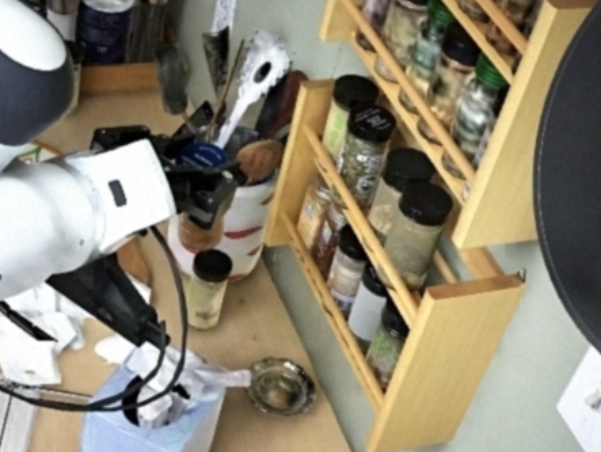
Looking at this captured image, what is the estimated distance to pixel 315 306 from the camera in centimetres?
141.1

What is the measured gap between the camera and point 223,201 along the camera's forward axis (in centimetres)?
92.9

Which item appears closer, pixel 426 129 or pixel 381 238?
pixel 426 129

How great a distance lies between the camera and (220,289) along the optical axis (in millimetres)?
1377

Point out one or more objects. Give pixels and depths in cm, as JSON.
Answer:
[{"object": "wall spice rack", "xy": [468, 321], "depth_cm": 97.8}]

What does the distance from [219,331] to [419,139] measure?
0.530m

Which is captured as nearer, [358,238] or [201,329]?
[358,238]

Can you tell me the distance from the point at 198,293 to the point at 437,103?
1.730ft

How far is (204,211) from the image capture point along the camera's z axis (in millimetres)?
922

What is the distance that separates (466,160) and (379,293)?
0.811 feet

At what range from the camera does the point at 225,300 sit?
4.835 feet

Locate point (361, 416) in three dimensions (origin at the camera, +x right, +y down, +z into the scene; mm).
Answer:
(74, 230, 1315)

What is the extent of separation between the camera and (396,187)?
1039 mm

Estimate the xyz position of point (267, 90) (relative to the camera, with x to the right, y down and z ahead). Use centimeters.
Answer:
(-4.3, -17.8, 141.7)

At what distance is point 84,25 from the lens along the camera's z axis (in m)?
1.693

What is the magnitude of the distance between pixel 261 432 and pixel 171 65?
1.613 feet

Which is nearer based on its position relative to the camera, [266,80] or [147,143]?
[147,143]

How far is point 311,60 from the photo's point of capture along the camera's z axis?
4.436 feet
